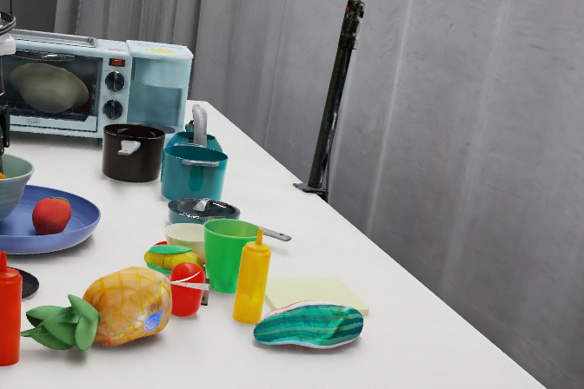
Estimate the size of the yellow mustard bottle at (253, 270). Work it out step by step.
True size ≈ 11.7 cm
Endpoints: (245, 323), (260, 227)
Size in the image = sqrt((260 - 245)^2 + (323 - 227)^2) = 97 px
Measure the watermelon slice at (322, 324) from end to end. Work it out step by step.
True size ≈ 12.8 cm
Endpoints: (257, 324), (363, 324)
Size in the image = 363 - 257 = 106 px
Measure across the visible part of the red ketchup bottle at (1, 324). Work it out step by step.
True size ≈ 11.6 cm
Endpoints: (0, 366), (4, 250)
Size in the image = sqrt((4 - 0)^2 + (366 - 250)^2) = 116 px
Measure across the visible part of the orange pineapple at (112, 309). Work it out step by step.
True size ≈ 18.3 cm
Endpoints: (30, 337), (194, 283)
Size in the image = sqrt((194 - 30)^2 + (337 - 283)^2) = 173 px
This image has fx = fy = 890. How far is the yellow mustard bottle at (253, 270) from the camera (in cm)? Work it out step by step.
Depth = focal length * true size / size in the image = 890 * 11.7 / 97 = 107.4 cm
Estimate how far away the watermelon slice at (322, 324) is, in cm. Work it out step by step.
Depth = focal length * true size / size in the image = 890 * 12.8 / 106 = 107.5 cm
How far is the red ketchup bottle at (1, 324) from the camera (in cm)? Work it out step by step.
Depth = focal length * true size / size in the image = 890 * 11.6 / 116 = 89.0 cm
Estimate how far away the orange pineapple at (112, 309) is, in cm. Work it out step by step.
Depth = focal length * true size / size in the image = 890 * 18.3 / 173 = 94.1 cm
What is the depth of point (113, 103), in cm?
176.5
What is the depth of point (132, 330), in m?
0.936
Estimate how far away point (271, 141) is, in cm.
258.9
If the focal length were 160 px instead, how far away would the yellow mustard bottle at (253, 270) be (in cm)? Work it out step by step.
Depth = focal length * true size / size in the image = 160 * 11.7 / 97 = 19.3 cm
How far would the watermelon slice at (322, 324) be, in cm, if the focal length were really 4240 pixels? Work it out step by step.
Depth = focal length * true size / size in the image = 4240 * 12.8 / 106 = 512.0 cm
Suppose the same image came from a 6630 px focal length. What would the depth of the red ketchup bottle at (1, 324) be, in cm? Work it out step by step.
Depth = focal length * true size / size in the image = 6630 * 11.6 / 116 = 663.0 cm
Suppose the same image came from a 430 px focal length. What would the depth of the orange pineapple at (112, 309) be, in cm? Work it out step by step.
Depth = focal length * true size / size in the image = 430 * 18.3 / 173 = 45.5 cm
